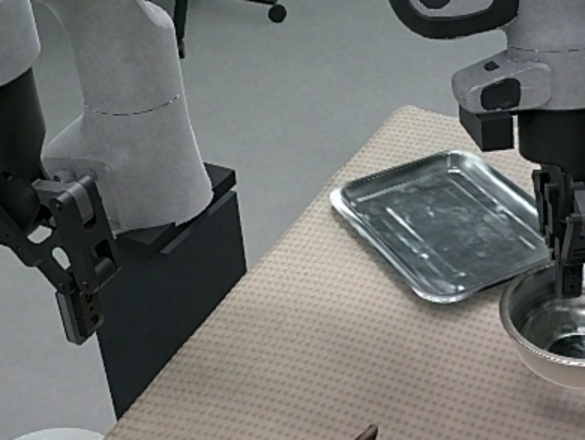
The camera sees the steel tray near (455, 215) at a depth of 1.25 m.
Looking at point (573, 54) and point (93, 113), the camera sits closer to point (573, 54).
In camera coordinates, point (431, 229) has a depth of 1.23 m.
